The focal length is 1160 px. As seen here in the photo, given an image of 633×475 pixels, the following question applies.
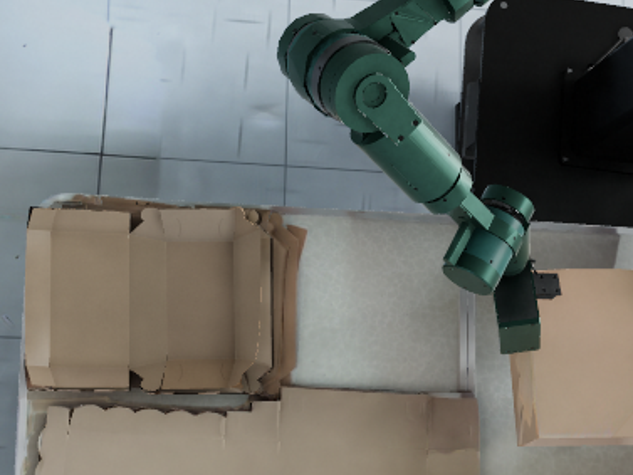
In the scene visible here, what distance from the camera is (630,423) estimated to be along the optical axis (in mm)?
1381

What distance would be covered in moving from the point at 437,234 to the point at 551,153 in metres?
0.47

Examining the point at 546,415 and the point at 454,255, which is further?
the point at 546,415

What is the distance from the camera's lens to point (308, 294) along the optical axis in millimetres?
1588

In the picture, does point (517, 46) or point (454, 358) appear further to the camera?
point (517, 46)

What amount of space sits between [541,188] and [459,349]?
1.610 ft

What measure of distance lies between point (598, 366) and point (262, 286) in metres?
0.45

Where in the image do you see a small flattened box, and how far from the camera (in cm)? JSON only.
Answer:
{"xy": [291, 264], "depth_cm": 158.8}

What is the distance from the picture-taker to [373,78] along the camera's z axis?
869mm

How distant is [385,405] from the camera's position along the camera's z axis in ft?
5.12

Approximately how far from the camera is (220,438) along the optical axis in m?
1.52

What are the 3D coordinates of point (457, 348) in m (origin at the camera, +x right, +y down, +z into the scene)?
(0.195, 0.154, 1.614)

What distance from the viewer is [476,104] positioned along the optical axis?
205.1cm

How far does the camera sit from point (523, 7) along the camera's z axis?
6.746 feet

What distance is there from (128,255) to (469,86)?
0.83 metres

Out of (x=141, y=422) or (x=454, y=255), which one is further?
(x=141, y=422)

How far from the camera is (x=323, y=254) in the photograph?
1602 mm

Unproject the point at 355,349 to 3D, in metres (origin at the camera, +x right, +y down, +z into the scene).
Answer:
(0.053, 0.154, 1.586)
